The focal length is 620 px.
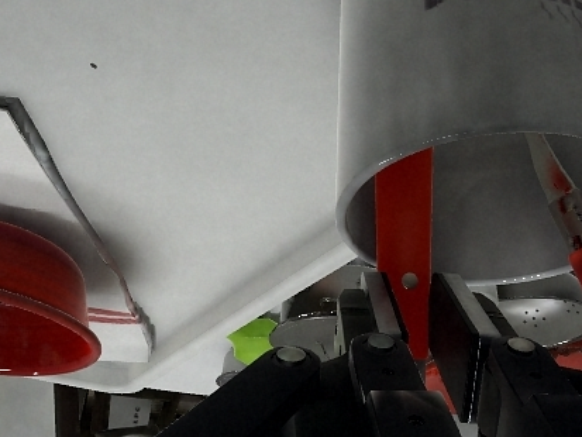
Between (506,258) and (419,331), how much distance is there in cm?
4.4

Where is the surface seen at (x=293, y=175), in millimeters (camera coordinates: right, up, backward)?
(2, 22, -315)

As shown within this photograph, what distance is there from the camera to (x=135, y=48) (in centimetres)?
24.3

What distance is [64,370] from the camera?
16.92 inches

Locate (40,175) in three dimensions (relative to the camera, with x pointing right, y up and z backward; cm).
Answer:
(-12.8, 2.2, -31.9)

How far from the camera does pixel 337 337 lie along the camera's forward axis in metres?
0.152

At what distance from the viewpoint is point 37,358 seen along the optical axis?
0.440m

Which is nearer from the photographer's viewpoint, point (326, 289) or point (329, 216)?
point (329, 216)

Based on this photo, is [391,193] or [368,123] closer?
[368,123]

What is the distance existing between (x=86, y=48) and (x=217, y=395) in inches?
7.15

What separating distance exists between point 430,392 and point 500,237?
10.6 centimetres

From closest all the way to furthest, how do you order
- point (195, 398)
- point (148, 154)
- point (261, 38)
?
point (261, 38)
point (148, 154)
point (195, 398)

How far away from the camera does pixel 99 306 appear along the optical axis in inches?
18.76

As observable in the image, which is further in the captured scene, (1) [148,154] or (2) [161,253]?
(2) [161,253]

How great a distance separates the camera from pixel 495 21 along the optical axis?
0.452ft

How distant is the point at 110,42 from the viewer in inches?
9.49

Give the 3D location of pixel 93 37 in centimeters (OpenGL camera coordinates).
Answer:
(-7.7, 7.0, -23.9)

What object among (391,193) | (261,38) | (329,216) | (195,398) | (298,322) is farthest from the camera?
(195,398)

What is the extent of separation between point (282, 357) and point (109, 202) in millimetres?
256

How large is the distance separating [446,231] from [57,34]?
0.165 meters

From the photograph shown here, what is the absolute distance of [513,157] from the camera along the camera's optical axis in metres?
0.205

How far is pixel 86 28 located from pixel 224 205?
0.441 ft

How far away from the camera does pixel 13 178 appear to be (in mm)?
324
